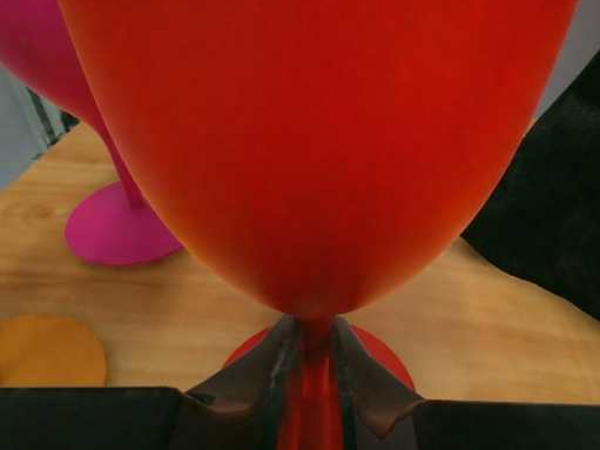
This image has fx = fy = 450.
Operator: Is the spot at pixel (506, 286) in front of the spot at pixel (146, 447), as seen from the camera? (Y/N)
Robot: N.
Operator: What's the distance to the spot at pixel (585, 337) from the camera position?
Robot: 7.1 inches.
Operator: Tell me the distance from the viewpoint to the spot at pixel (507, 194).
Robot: 7.5 inches.
